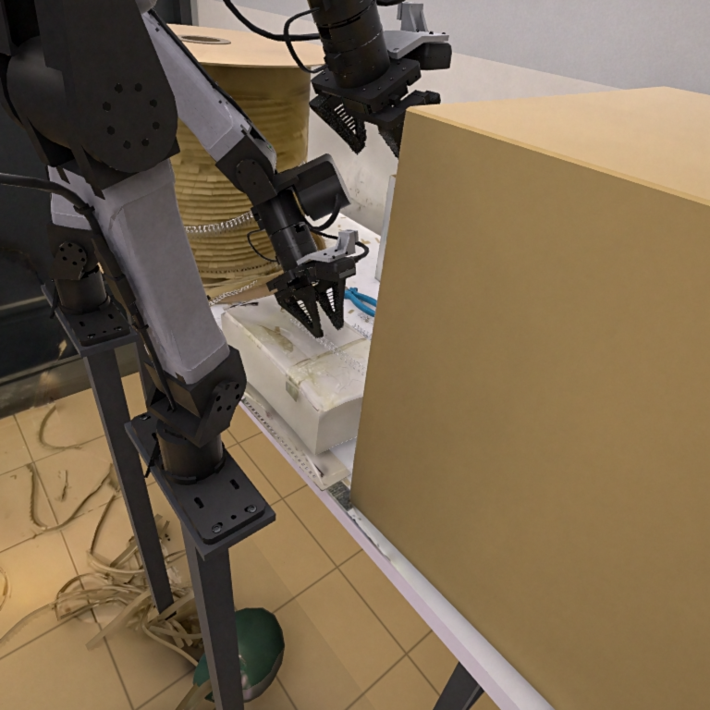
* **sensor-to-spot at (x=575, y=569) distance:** 39 centimetres
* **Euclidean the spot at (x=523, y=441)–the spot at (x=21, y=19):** 43 centimetres
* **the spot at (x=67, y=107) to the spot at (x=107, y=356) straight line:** 62 centimetres
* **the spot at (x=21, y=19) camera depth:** 29 centimetres
